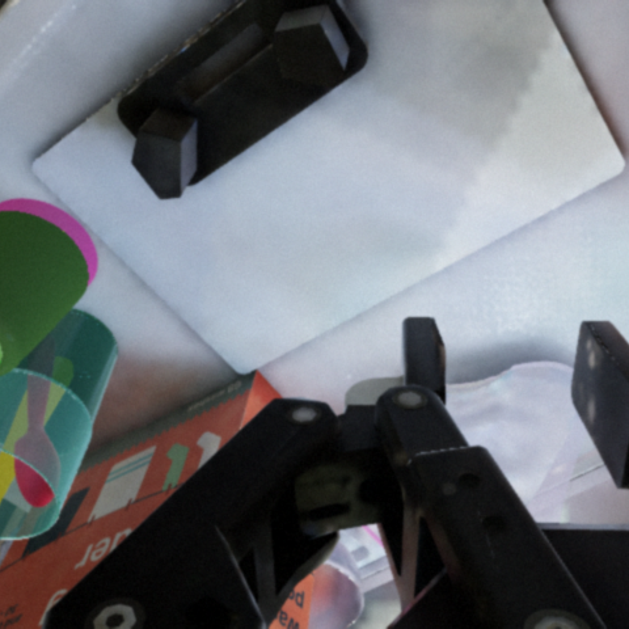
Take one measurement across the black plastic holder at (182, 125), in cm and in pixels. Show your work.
True size: about 13.3 cm
Opposite edges: (132, 154), (344, 5)
Size in pixels = sqrt((344 - 132)^2 + (154 - 5)^2) = 259 px
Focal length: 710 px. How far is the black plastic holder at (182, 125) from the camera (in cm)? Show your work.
Distance from the camera = focal length * true size / size in pixels = 710 * 13.3 / 259 = 36.5 cm
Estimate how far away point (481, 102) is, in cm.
39.7
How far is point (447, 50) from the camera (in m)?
0.381
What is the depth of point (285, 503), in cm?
12.0
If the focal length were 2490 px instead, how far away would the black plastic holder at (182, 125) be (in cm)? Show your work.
Distance from the camera = focal length * true size / size in pixels = 2490 * 13.3 / 259 = 127.9 cm
